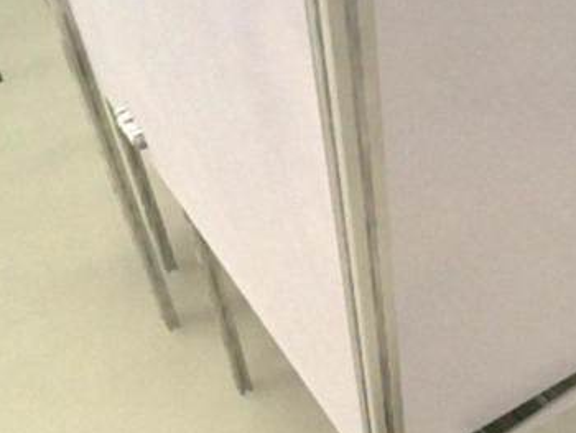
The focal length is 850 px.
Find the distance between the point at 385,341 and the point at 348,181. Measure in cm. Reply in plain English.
Approximately 18.4 centimeters.
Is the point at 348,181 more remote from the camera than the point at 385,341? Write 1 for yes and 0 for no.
0
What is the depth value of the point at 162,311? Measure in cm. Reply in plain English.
205.5 centimeters, roughly.
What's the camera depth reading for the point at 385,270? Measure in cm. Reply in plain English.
The camera is 61.5 centimeters from the point at 385,270.
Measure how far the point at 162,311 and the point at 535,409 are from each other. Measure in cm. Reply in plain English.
About 127.5 centimeters apart.
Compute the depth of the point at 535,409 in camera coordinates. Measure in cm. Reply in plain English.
I'd estimate 91.6 centimeters.
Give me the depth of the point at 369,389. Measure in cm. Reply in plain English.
It's roughly 70.0 centimeters from the lens.
